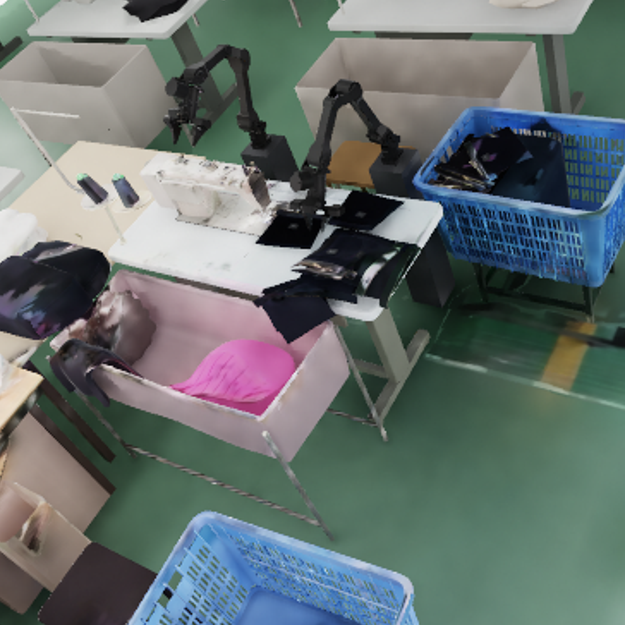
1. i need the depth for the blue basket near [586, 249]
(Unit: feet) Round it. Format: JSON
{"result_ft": 9}
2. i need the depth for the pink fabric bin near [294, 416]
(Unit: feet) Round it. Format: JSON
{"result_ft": 8}
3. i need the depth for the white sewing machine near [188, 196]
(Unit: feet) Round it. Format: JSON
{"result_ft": 10}
